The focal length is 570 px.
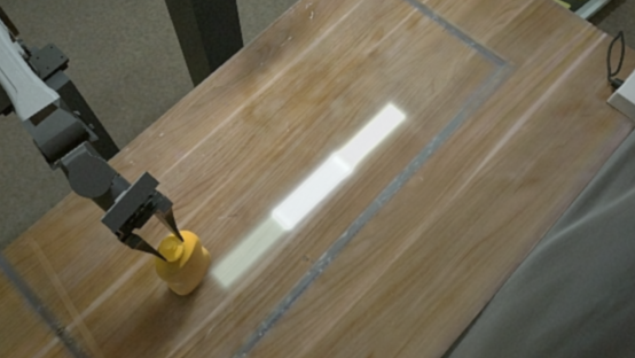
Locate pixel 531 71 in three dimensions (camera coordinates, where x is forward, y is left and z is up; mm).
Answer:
(1267, -460, 232)

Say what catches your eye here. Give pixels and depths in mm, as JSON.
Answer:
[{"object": "yellow mustard bottle", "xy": [186, 270], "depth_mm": 966}]

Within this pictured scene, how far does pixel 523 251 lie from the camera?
1112mm

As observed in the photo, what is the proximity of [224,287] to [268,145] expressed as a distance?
309mm

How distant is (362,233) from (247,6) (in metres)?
1.588

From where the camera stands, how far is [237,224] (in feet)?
3.676

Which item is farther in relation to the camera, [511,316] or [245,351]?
[245,351]

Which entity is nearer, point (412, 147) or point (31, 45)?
point (412, 147)

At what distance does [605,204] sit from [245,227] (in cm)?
61.6

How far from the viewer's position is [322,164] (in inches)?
46.20

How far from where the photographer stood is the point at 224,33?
63.72 inches

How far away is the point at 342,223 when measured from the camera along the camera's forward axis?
1.126 meters

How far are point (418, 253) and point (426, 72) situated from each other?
40.6 cm

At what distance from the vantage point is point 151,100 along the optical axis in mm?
2221

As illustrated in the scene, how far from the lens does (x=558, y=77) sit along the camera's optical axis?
126.2 cm

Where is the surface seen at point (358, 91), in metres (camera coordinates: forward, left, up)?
(1.242, -0.087, 0.191)

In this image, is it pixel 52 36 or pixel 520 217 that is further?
pixel 52 36

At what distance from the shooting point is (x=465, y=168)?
1.176 m
